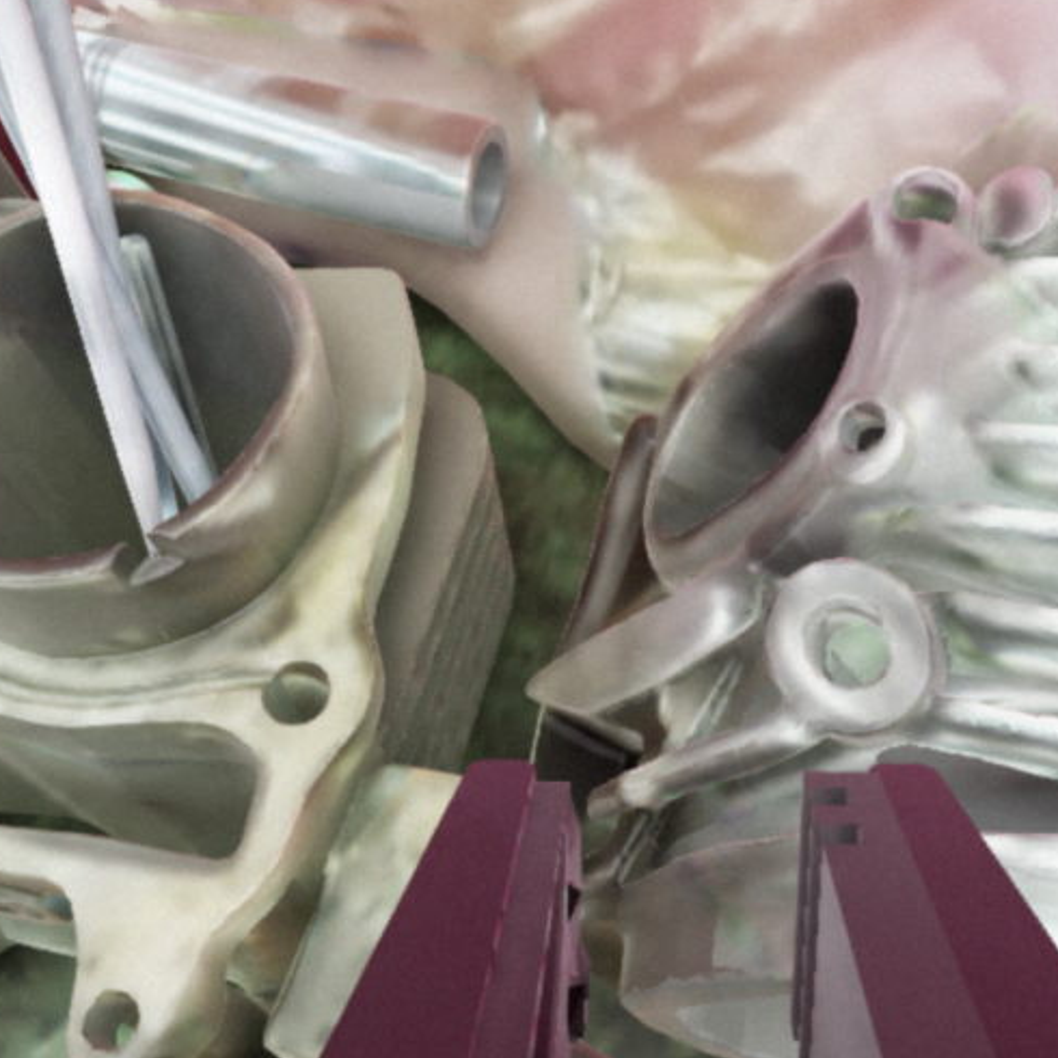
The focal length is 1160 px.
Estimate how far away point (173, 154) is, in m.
0.23
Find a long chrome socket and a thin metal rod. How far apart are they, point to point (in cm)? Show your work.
Long chrome socket: at (165, 109), depth ≈ 22.5 cm
Thin metal rod: at (175, 437), depth ≈ 18.0 cm
Difference across the image ≈ 7.4 cm
Depth difference = 22.5 − 18.0 = 4.5 cm
Straight-line distance = √(difference across the image² + depth difference²) = √(7.4² + 4.5²) = 8.7 cm
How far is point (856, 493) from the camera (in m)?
0.13
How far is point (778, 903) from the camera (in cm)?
11.7
